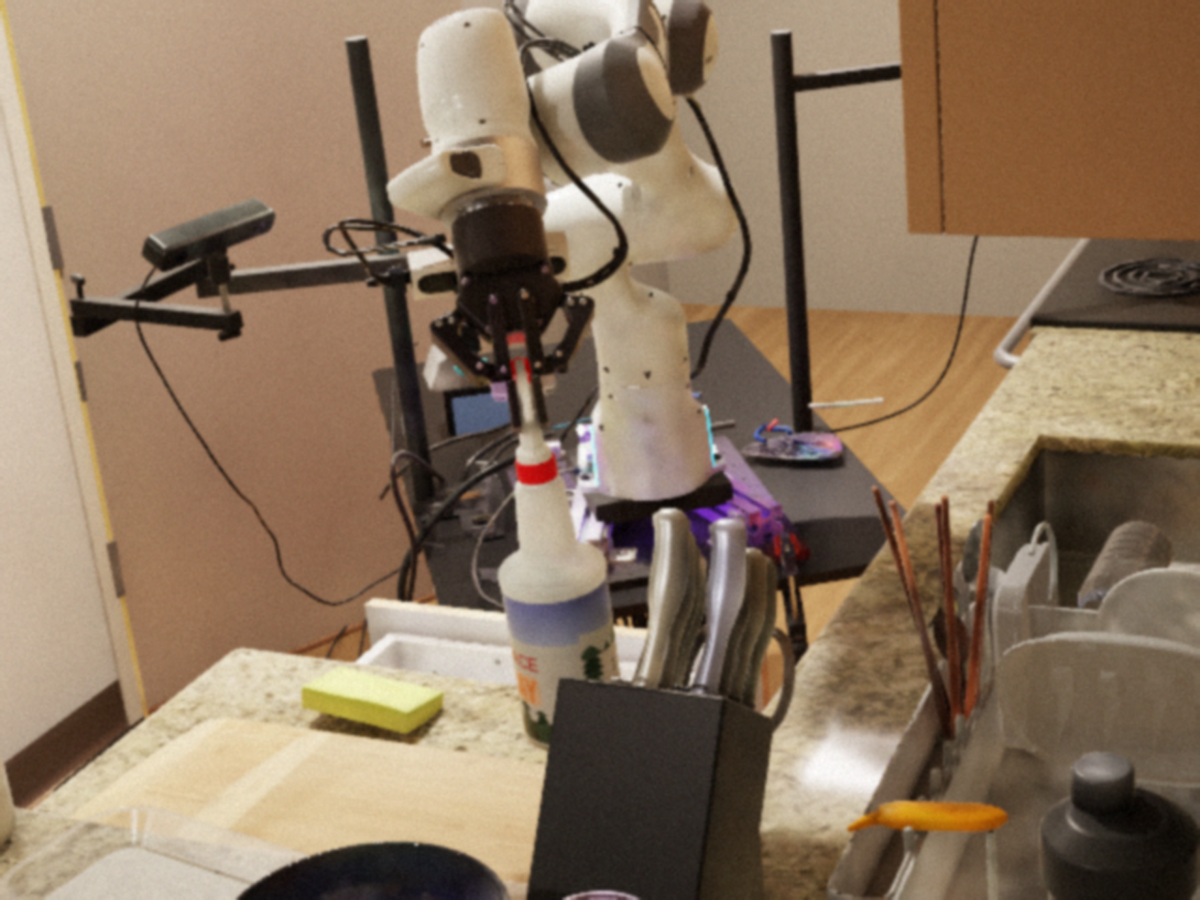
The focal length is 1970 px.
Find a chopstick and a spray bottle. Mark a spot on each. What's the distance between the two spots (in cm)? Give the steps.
Chopstick: pixel (936, 689), depth: about 158.2 cm
Spray bottle: pixel (540, 597), depth: about 154.6 cm
Gap across the image: about 32.5 cm
Depth gap = 158.2 - 154.6 = 3.6 cm
Distance = sqrt(gap across the image^2 + depth gap^2) = sqrt(32.5^2 + 3.6^2) = 32.7 cm
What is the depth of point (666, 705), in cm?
137.6
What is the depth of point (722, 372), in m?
3.02
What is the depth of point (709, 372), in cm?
302.0
